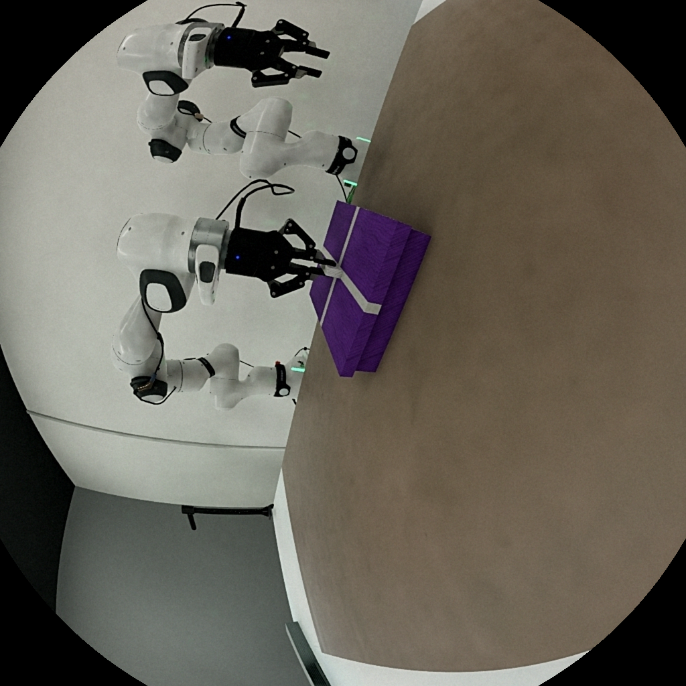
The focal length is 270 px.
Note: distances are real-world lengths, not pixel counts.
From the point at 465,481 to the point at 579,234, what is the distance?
23.1 centimetres

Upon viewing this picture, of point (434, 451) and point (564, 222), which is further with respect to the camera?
point (434, 451)

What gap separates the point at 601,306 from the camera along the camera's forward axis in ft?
0.393

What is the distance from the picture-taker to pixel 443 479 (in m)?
0.242

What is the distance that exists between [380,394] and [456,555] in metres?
0.241

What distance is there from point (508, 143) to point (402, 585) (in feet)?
1.739

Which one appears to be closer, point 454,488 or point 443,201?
point 454,488

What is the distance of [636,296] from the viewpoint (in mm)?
95

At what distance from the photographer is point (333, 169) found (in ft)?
2.111

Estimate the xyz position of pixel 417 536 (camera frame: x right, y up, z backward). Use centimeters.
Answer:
(8.8, -22.8, -25.6)

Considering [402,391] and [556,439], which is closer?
[556,439]

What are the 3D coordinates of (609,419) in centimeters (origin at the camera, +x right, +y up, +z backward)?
(16.7, -4.8, -10.7)

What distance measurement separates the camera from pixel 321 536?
541mm

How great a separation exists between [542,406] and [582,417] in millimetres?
34

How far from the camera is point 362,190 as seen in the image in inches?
21.11

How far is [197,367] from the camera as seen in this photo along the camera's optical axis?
2.671ft

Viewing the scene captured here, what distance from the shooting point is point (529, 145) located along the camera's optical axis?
0.161 m
